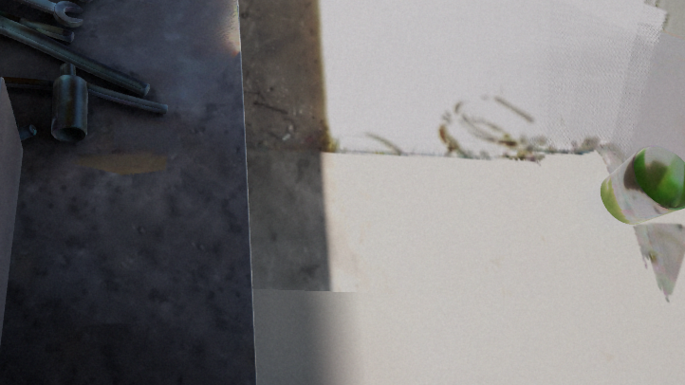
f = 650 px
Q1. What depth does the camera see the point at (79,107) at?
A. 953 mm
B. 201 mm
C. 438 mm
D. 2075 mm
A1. C

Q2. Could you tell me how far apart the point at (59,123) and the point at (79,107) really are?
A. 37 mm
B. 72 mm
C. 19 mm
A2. C

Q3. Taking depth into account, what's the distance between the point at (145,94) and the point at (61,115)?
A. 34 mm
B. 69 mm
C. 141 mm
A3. B

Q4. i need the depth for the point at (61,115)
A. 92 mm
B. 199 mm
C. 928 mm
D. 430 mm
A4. D

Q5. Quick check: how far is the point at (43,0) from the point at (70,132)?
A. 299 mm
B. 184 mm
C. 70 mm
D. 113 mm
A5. D

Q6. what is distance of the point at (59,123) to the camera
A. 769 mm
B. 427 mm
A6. B

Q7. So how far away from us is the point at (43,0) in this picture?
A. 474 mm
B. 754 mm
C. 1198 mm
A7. A

